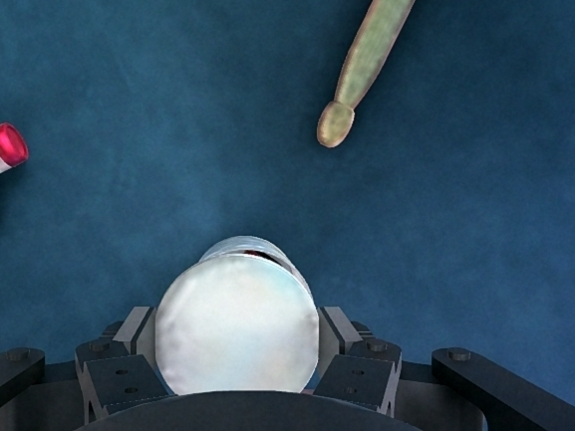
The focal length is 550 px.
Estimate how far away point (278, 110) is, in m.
0.251
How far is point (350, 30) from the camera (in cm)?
24.8
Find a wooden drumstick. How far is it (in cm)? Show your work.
Pixel: (356, 63)
Edges: (355, 36), (388, 53)
Span in pixels = √((388 - 355)² + (53 - 36)²) = 37 px
Physical span ≈ 1.6 cm
Depth = focal length · physical span / span in pixels = 550 · 1.6 / 37 = 23.8 cm
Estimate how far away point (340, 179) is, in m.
0.253
